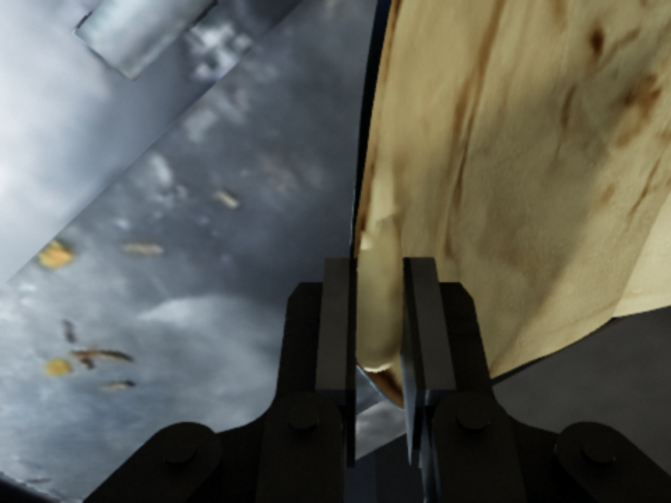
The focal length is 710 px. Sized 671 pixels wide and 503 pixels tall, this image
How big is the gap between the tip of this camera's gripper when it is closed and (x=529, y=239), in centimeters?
9.0

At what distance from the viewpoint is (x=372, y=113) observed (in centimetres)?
13.2

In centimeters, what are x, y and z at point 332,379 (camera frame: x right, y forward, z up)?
(-0.1, 11.9, -2.1)

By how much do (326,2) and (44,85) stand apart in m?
0.093

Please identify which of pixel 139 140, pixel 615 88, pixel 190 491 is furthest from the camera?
pixel 139 140

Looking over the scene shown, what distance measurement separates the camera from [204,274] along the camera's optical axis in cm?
28.4

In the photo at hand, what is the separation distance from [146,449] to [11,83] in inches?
6.41

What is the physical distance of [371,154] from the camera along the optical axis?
0.136m

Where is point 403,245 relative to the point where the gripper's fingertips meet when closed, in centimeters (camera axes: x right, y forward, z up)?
(0.5, 0.1, 1.4)

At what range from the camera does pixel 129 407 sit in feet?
1.106

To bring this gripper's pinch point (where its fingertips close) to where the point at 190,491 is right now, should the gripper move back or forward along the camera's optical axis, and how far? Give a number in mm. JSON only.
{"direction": "back", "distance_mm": 45}

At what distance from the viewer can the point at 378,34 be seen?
126 mm

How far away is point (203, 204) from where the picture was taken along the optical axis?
0.262 metres

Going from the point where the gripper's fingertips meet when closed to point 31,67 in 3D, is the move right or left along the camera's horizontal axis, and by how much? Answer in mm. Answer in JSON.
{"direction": "left", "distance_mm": 103}

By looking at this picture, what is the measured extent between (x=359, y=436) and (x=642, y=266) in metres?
0.160

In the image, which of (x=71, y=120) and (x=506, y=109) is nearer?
(x=506, y=109)

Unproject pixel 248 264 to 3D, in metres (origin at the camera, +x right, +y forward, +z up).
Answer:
(-0.034, 0.281, -0.005)

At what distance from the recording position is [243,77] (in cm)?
22.9

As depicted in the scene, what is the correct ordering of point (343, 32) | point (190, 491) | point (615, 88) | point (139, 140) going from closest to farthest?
point (190, 491), point (615, 88), point (343, 32), point (139, 140)

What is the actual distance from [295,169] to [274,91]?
3.1 cm

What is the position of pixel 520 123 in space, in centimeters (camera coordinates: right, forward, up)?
(4.8, 18.3, 3.3)

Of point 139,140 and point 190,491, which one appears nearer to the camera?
point 190,491

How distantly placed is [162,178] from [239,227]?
0.034 meters

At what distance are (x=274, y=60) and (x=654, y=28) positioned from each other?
0.112m

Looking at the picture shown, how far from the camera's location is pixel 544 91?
184mm

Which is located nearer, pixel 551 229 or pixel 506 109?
pixel 506 109

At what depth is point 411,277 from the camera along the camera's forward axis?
0.138 metres
